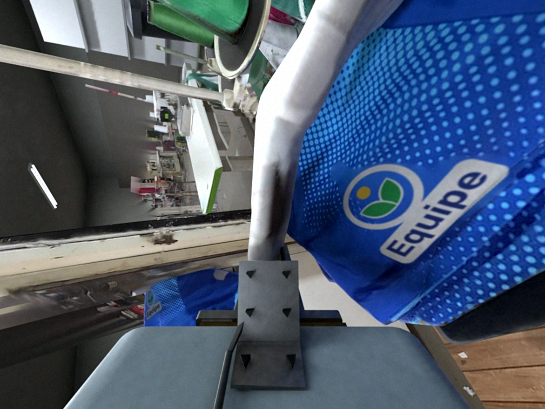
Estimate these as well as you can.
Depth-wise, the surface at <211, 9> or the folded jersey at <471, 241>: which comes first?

folded jersey at <471, 241>

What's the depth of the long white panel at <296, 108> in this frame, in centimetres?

11.2

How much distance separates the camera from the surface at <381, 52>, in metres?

0.158

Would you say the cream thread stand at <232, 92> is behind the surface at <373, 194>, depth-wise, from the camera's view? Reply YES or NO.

YES

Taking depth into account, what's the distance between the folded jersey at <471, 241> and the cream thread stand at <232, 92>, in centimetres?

29.7

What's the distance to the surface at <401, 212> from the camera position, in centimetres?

15.4

